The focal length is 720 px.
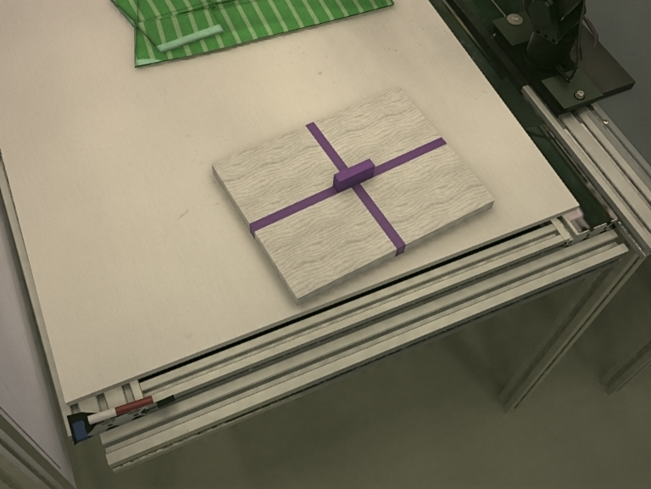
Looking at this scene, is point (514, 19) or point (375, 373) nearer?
point (514, 19)

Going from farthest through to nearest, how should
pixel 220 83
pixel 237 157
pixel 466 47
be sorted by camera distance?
pixel 466 47
pixel 220 83
pixel 237 157

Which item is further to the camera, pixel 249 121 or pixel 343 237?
pixel 249 121

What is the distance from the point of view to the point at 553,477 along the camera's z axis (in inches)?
60.90

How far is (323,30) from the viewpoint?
3.754ft

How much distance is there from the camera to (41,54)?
1.084m

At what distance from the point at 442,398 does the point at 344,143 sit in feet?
2.737

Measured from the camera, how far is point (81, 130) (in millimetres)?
1011

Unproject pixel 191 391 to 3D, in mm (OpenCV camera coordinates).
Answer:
(-160, 175, 854)

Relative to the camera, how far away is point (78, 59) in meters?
1.083

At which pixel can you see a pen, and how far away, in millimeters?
[118,411], 804 millimeters

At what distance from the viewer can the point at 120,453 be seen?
2.660 feet

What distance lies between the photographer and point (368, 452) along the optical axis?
61.16 inches

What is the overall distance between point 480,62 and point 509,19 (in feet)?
0.260

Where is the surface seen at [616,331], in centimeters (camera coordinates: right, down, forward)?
(70.8, 21.1, 174.2)

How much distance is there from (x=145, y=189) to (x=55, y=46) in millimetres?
314

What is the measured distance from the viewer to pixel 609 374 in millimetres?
1619

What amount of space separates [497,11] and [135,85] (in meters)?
0.599

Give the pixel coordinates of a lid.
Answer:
(300, 211)
